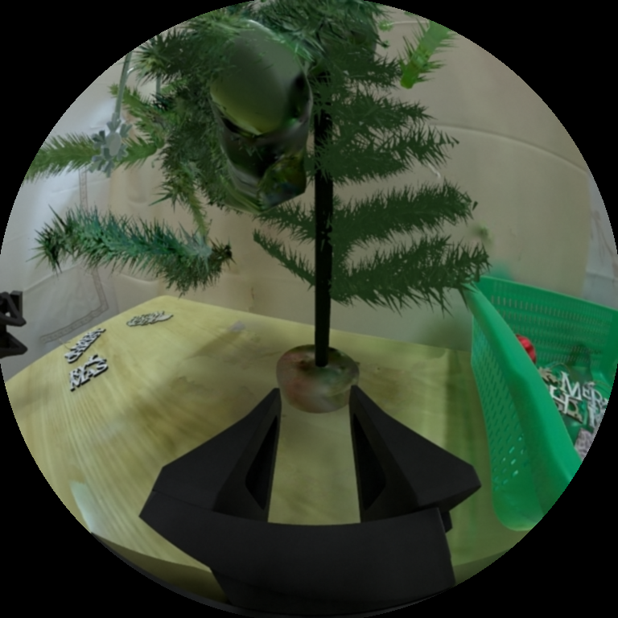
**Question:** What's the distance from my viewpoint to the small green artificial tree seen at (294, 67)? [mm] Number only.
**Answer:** 42

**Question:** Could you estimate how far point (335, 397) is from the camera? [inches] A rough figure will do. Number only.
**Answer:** 6

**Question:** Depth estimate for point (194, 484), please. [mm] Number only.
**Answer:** 34

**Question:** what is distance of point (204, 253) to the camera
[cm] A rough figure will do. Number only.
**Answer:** 11

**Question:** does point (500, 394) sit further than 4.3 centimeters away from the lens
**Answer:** Yes.

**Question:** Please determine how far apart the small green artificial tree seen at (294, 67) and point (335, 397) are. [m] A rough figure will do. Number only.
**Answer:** 0.19

